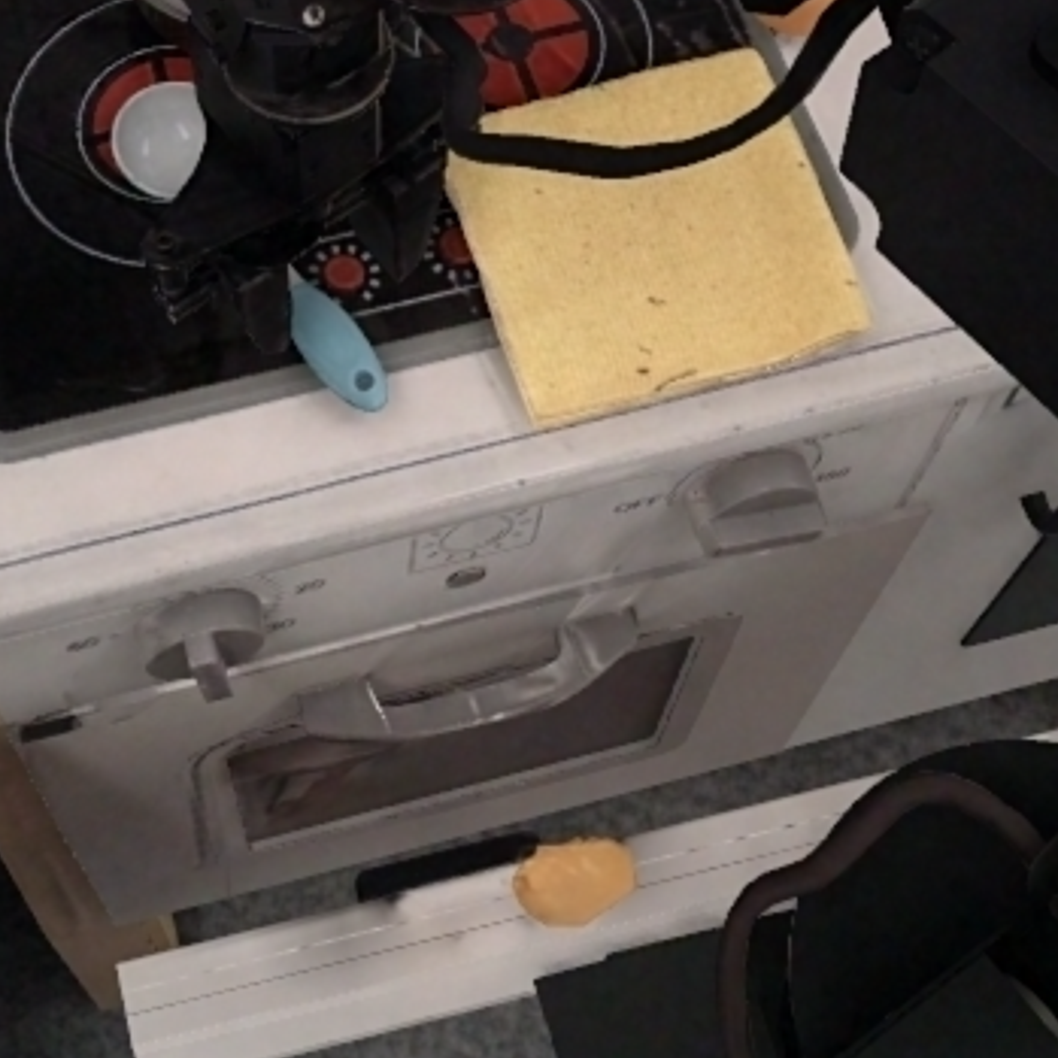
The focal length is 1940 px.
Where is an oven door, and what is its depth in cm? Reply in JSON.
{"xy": [441, 707], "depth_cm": 68.8}
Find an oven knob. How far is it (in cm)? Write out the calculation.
Location: (747, 510)
Opposite edges: (691, 524), (815, 487)
Apparent span = sqrt((815 - 691)**2 + (524 - 487)**2) = 129 px
Real span ~ 4.0 cm
Distance = focal length * real span / apparent span = 1940 * 4.0 / 129 = 60.2 cm
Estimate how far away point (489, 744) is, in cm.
82.6
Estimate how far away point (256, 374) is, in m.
0.58
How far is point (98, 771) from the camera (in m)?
0.72
